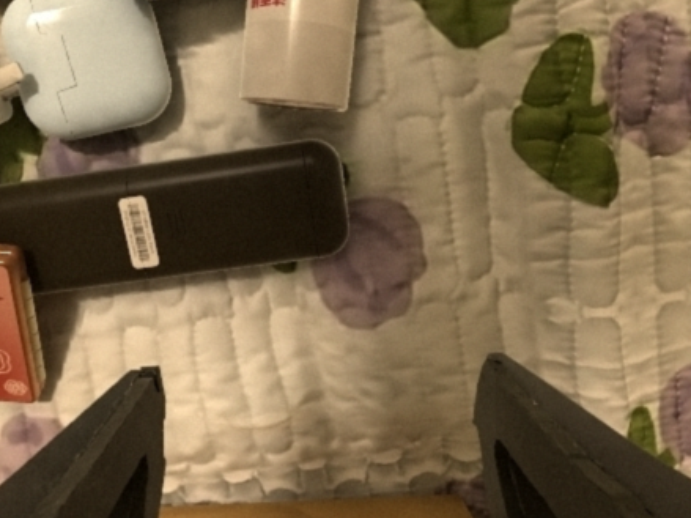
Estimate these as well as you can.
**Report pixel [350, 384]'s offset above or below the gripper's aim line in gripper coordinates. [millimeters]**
down 86 millimeters

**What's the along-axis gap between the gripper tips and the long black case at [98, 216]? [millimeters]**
around 92 millimeters

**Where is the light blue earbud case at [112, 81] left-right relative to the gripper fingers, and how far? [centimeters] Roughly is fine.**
left 7 centimeters

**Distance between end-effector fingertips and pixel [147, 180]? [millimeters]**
around 110 millimeters

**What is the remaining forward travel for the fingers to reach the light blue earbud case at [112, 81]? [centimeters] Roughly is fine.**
around 12 centimeters

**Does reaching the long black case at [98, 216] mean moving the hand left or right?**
left

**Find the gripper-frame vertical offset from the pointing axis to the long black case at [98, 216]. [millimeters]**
down 18 millimeters

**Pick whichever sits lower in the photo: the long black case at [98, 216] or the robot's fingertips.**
the robot's fingertips

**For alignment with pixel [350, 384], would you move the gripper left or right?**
right

